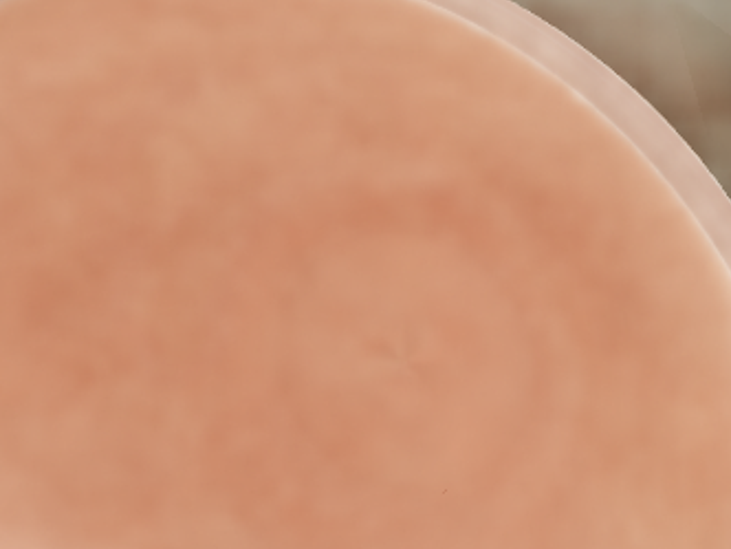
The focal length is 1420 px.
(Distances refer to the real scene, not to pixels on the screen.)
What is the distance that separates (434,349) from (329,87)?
0.050 meters

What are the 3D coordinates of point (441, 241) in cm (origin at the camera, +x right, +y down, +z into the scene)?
(1.3, -0.5, 23.5)

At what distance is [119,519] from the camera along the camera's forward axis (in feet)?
0.812

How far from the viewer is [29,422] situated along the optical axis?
9.45 inches

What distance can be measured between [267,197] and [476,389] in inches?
1.87

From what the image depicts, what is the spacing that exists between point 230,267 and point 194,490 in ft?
0.131

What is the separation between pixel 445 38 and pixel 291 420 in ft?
0.282

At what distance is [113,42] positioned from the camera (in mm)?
201

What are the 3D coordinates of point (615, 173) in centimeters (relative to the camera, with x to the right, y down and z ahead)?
(3.5, -1.4, 19.9)

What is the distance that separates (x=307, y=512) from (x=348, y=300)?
0.040m

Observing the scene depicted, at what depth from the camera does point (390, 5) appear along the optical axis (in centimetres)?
18.6

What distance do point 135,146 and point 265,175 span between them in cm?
2.2

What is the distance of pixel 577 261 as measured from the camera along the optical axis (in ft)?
0.731

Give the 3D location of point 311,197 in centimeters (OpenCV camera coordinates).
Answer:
(-0.9, -1.3, 23.8)

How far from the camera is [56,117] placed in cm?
21.3

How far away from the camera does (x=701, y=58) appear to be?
232mm

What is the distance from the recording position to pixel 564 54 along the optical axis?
150 millimetres

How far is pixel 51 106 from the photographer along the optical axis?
0.211m
